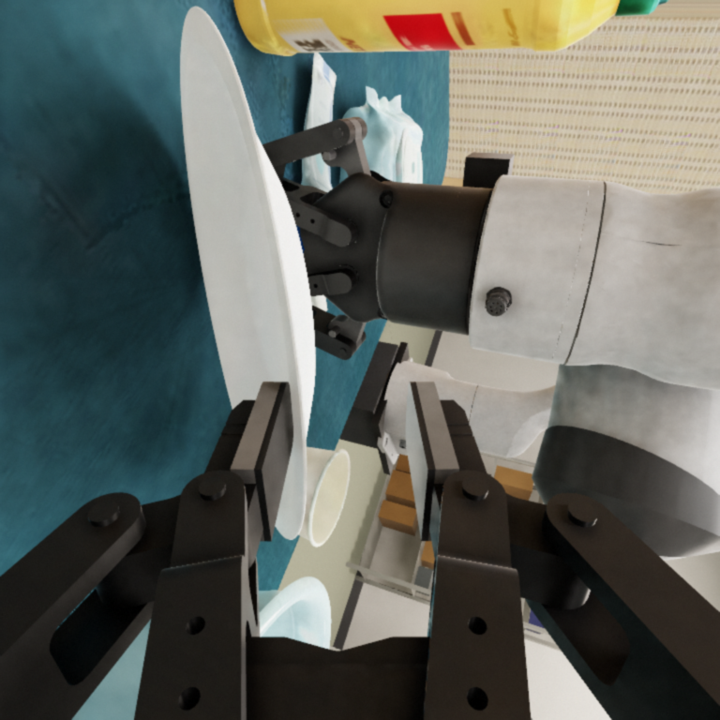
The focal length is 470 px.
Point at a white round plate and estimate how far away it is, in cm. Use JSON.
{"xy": [252, 299], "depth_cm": 25.5}
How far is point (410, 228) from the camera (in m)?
0.22
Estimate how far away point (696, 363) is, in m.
0.19
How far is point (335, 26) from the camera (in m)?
0.27
